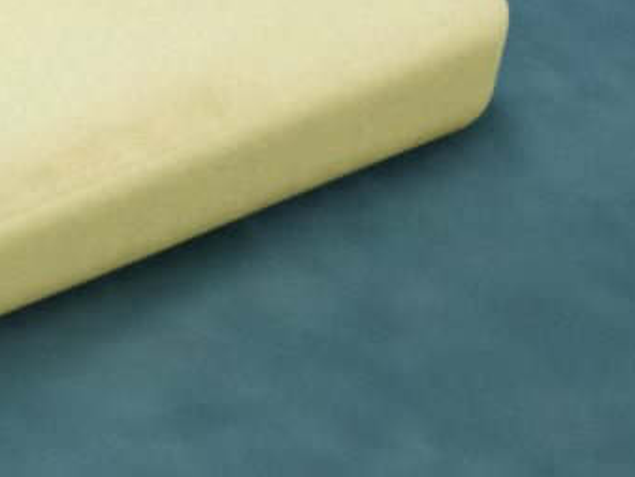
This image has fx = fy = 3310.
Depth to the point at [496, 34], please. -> 42.1 cm.
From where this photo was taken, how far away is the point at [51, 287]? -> 40.2 cm.
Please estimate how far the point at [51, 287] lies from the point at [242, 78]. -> 3.5 cm.
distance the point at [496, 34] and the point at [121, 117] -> 5.2 cm.
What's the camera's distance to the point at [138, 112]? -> 40.0 cm.
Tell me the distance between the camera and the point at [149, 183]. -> 39.7 cm.
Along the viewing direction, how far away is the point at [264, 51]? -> 40.9 cm.
